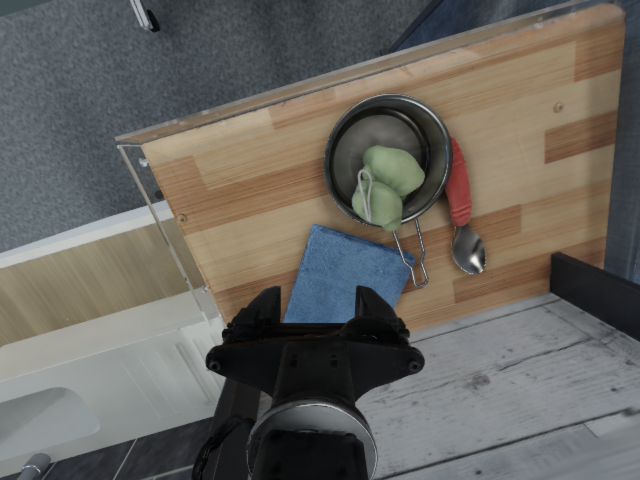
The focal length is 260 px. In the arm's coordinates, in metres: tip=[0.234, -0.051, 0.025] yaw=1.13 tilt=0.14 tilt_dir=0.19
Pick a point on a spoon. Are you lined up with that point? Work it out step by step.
Spoon: at (470, 261)
Where the gripper would land: (312, 265)
Gap right in the image ≈ 0.156 m
Gap up in the image ≈ -0.002 m
Image right, in the arm's axes = (cos(yaw), sin(yaw)) = (cos(1.13), sin(1.13)) = (0.427, 0.904)
Image up, in the arm's axes = (-sin(yaw), cos(yaw)) = (-0.904, 0.427)
Move = gap right × image right + gap up × image up = 0.156 × (0.427, 0.904) + (-0.002) × (-0.904, 0.427) = (0.068, 0.140) m
Target = tip + move = (0.234, -0.051) + (0.068, 0.140) = (0.302, 0.089) m
Length of the move = √(0.068² + 0.140²) = 0.156 m
Lined up (within 0.02 m)? 0.156 ≥ 0.02, so no
